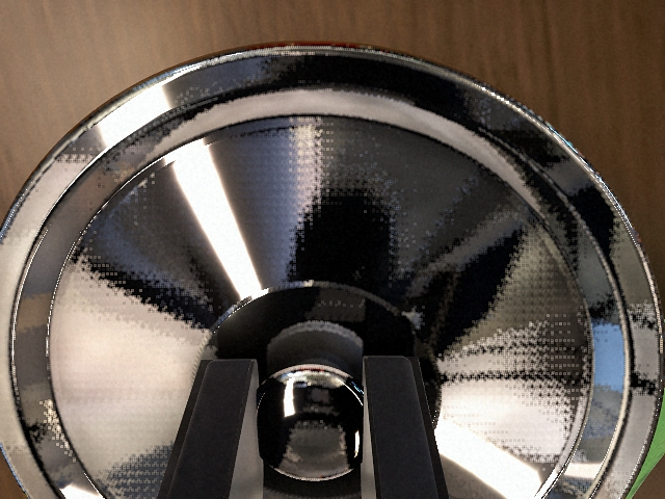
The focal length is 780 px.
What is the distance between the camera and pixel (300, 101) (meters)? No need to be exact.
That's 0.10 meters.
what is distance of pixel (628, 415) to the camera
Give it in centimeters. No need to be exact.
11 centimeters, roughly.
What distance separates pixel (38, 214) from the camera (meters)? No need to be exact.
I'd say 0.10 meters.
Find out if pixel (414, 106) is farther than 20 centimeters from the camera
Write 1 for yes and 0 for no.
0
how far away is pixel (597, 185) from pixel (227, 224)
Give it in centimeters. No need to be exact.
It's about 5 centimeters.
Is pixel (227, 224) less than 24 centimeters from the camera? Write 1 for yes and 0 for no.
1
